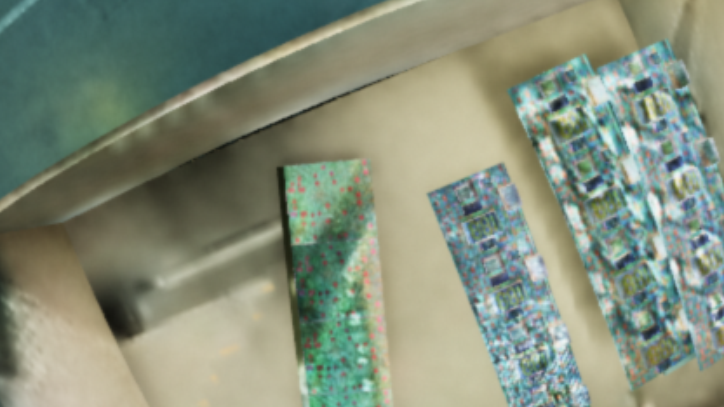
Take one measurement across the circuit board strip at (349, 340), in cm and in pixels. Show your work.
Physical size ≈ 3.3 cm
Edges: (296, 346), (386, 337)
Apparent size = √((386 − 296)² + (346 − 337)²) = 90 px
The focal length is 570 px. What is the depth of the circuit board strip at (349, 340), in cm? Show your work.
Depth = focal length × physical size / apparent size = 570 × 3.3 / 90 = 20.9 cm
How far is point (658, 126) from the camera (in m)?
0.170
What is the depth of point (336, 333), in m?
0.200
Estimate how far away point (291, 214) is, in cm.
20.1
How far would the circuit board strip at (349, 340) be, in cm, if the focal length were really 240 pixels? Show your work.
Depth = focal length × physical size / apparent size = 240 × 3.3 / 90 = 8.8 cm
